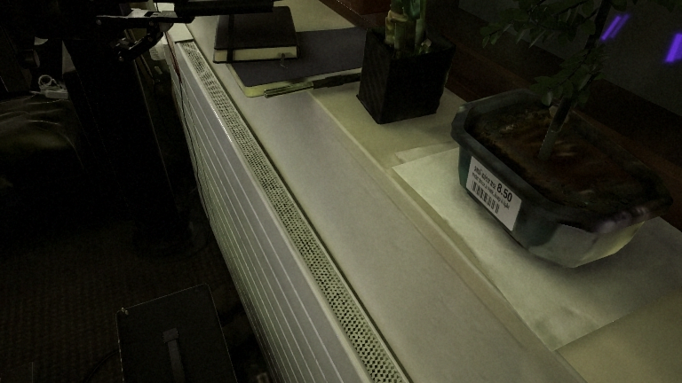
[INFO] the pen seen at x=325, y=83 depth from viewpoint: 46.6 centimeters
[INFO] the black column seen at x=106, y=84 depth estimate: 133.0 centimeters
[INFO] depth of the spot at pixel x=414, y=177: 35.8 centimeters
